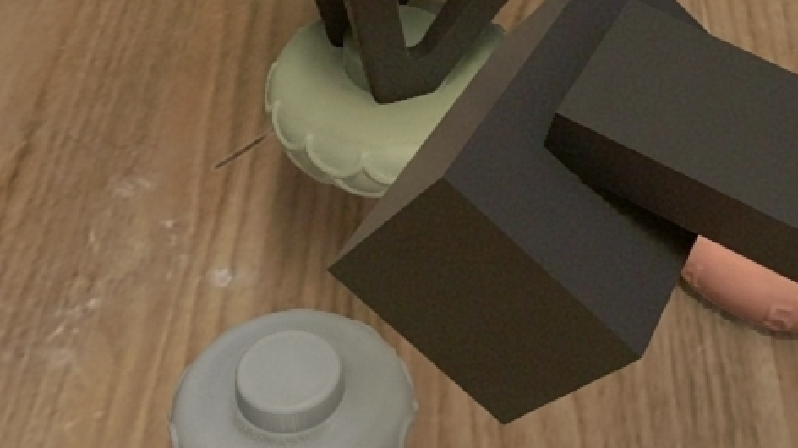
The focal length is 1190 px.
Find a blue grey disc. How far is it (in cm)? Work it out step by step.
Position in the image: (322, 393)
Endpoints: (172, 400), (413, 400)
Span in pixels = 413 − 172 = 241 px
Actual span ≈ 5.9 cm
Depth = focal length × actual span ÷ span in pixels = 1190 × 5.9 ÷ 241 = 29.1 cm
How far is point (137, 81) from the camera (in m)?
0.44
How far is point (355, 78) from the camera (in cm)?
28.7
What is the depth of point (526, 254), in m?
0.10
